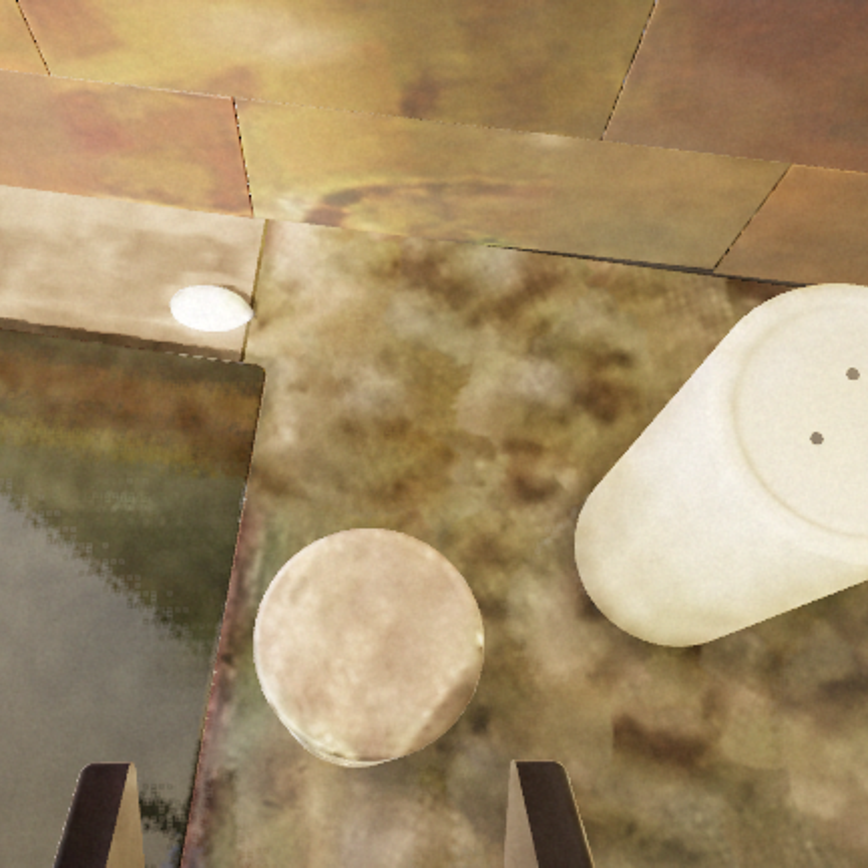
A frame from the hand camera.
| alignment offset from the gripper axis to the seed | Left by 2.4 cm; up by 2.9 cm |
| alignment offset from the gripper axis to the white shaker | Right by 6.4 cm; up by 4.0 cm |
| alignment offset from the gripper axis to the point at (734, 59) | Right by 6.2 cm; up by 8.4 cm |
